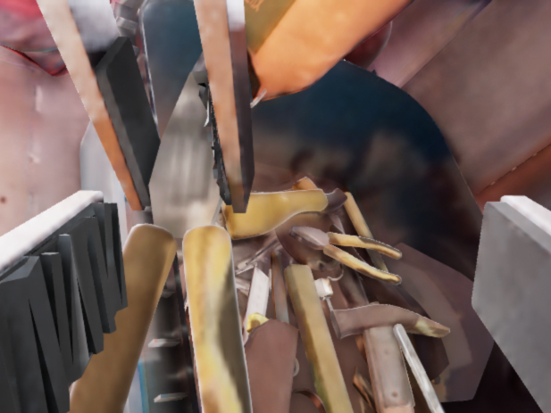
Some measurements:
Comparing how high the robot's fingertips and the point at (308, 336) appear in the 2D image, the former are higher.
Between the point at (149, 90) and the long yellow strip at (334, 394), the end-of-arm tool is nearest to the point at (149, 90).
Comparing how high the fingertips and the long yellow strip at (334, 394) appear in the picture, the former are higher.
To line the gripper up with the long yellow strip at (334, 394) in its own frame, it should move 1 inch right and 10 inches down.
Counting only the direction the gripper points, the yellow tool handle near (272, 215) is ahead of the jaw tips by 15 inches.
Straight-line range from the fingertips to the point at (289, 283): 16 inches.
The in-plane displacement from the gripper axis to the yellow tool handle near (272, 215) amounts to 1 inch left and 5 inches down.
